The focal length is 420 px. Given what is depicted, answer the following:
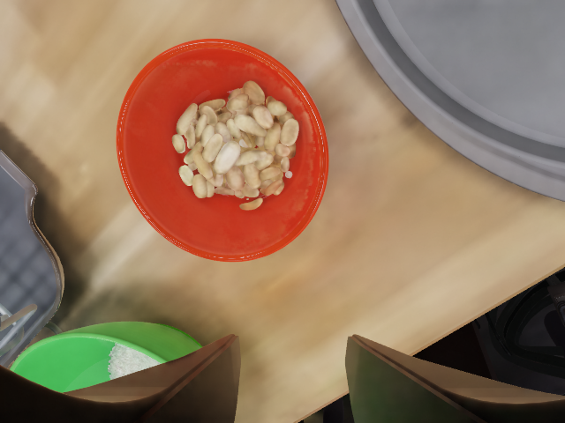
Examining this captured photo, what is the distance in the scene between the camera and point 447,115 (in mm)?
218

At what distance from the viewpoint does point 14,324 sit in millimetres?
273

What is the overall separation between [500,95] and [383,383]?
0.192 meters

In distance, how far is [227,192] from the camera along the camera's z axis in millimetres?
257

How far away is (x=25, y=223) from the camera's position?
28.2 cm

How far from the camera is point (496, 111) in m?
0.221

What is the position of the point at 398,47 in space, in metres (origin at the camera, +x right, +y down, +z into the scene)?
(0.061, -0.086, 0.220)

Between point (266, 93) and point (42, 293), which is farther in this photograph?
point (42, 293)

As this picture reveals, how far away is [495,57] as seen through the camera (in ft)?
0.700

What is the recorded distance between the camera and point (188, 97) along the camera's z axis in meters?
0.239

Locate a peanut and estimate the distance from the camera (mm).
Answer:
(190, 113), 238 mm

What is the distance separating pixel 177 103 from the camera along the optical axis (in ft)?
0.778

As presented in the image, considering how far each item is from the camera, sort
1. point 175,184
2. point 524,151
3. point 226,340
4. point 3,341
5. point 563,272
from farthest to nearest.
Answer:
point 563,272 → point 3,341 → point 175,184 → point 524,151 → point 226,340

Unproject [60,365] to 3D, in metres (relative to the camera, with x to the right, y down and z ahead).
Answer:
(-0.157, 0.109, 0.297)

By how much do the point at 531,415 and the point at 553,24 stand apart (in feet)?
0.748

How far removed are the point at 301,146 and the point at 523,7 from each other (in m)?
0.128

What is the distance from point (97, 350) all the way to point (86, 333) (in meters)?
0.087

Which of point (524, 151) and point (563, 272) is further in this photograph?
point (563, 272)
